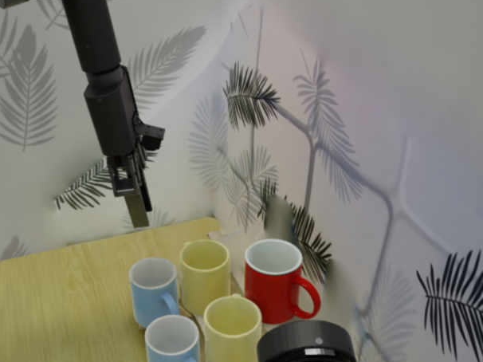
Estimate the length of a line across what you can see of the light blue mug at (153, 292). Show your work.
Actual size ≈ 7.8 cm
Edges: (131, 295), (177, 289)
Size in pixels = sqrt((177 - 131)^2 + (295 - 289)^2) = 46 px
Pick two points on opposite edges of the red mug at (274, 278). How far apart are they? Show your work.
Actual size ≈ 12.1 cm
Edges: (258, 240), (291, 318)
Size in pixels = sqrt((291 - 258)^2 + (318 - 240)^2) = 85 px
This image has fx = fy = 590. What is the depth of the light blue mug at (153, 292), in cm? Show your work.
Depth = focal length * actual size / size in pixels = 590 * 7.8 / 46 = 100.0 cm
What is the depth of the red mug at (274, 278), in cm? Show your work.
Depth = focal length * actual size / size in pixels = 590 * 12.1 / 85 = 84.0 cm
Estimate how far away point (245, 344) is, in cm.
79.0
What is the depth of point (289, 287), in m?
0.813
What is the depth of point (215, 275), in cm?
90.3
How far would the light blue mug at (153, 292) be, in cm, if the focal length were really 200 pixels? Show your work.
Depth = focal length * actual size / size in pixels = 200 * 7.8 / 46 = 33.9 cm
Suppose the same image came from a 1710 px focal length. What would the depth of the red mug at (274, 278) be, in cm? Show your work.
Depth = focal length * actual size / size in pixels = 1710 * 12.1 / 85 = 243.4 cm
